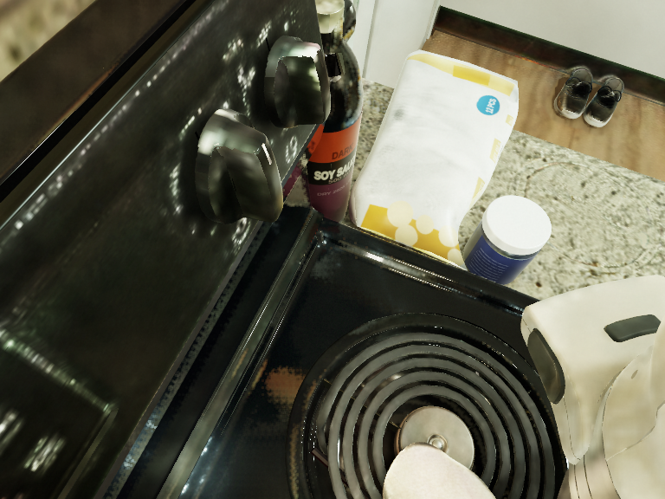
which is deeper the point at <31, 45> or the white plastic package @ <419, 175> The white plastic package @ <419, 175>, I'd say.
Find the real distance, not the image one, between the point at <463, 417> and the stove knob @ <248, 190>. Use metres. About 0.320m, straight-line.
What depth would a depth sensor at the camera report for the black shoe @ <571, 100> in metres? Its depth is about 1.968m.
Need the farther of the stove knob @ <248, 190> and the point at <587, 167> from the camera. I think the point at <587, 167>.
Who is nearer to the camera, the point at <569, 130> or the point at <154, 250>? Closer: the point at <154, 250>
Which is the far one, the point at <405, 396> or the point at <539, 111>? The point at <539, 111> lies farther out.
Is the point at <463, 417> at less than 0.18m from the camera? Return a boolean. False
